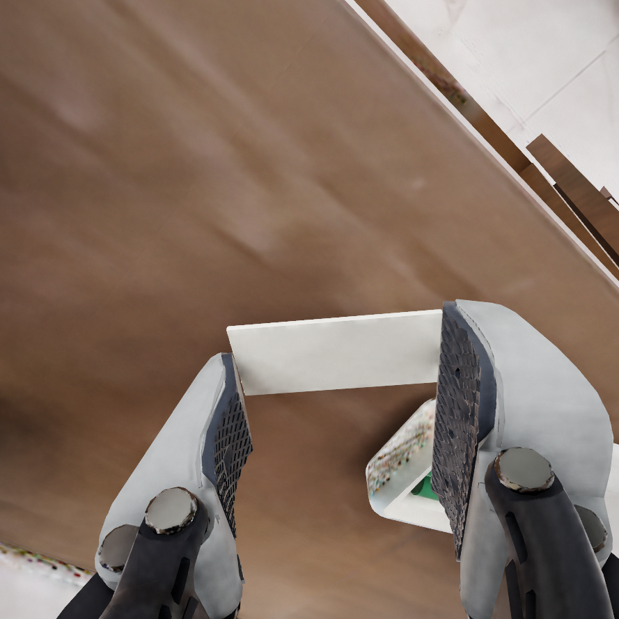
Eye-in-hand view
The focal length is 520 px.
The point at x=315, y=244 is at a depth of 13.8 cm.
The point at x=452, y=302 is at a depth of 10.0 cm.
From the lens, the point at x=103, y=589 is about 8.4 cm away.
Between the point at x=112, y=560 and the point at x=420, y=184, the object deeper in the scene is the point at x=420, y=184.
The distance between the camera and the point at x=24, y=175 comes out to 12.6 cm.
